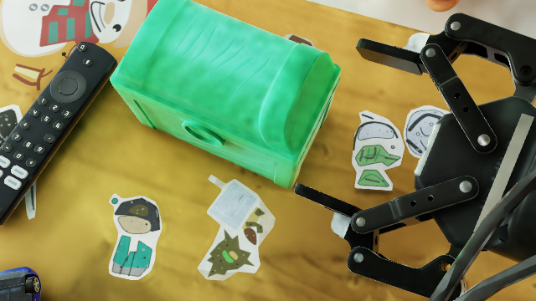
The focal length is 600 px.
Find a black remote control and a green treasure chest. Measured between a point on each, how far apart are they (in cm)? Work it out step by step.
Black remote control: at (73, 89), depth ≈ 45.9 cm
Green treasure chest: at (254, 93), depth ≈ 36.6 cm
Difference in the image plane ≈ 14.1 cm
Depth difference = 45.9 - 36.6 = 9.3 cm
Total distance = √(difference in the image plane² + depth difference²) = √(14.1² + 9.3²) = 16.9 cm
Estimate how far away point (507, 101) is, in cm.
30.6
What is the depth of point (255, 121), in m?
0.368
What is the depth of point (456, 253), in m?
0.304
